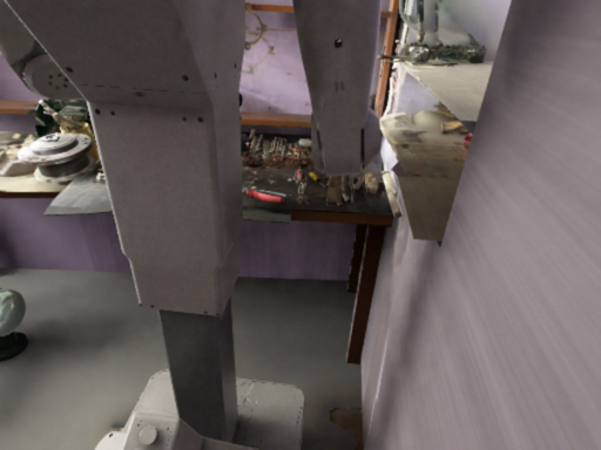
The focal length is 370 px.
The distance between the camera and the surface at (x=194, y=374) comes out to 830 mm.
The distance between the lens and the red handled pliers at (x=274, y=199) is 1053 mm.
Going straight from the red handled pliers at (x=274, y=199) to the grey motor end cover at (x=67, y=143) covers 665 mm.
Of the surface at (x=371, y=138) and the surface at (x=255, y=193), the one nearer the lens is the surface at (x=371, y=138).
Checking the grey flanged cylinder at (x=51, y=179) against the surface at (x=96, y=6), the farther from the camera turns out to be the grey flanged cylinder at (x=51, y=179).
